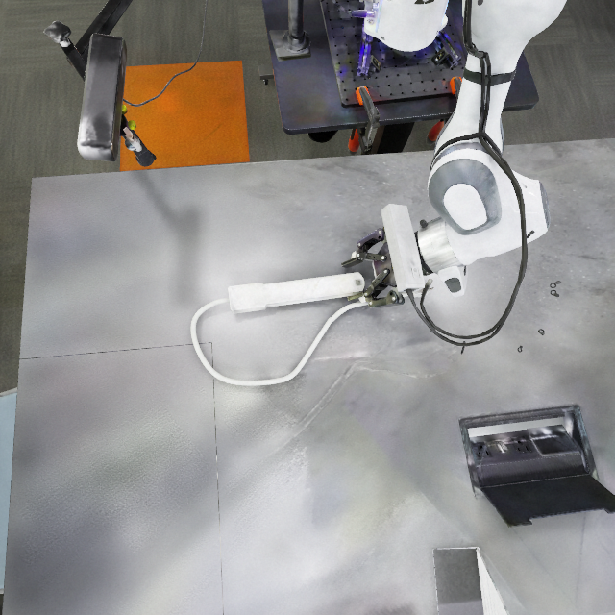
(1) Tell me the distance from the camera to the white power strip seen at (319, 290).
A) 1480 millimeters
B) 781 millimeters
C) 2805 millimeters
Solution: B
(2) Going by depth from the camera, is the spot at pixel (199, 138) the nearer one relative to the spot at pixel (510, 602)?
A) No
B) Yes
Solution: A
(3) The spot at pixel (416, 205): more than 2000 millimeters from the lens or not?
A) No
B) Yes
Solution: A
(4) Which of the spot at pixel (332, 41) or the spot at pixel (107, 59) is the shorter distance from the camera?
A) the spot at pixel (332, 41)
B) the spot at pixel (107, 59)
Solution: B
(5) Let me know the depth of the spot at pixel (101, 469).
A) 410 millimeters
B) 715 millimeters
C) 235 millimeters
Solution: B
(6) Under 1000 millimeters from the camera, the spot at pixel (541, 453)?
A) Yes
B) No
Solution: A
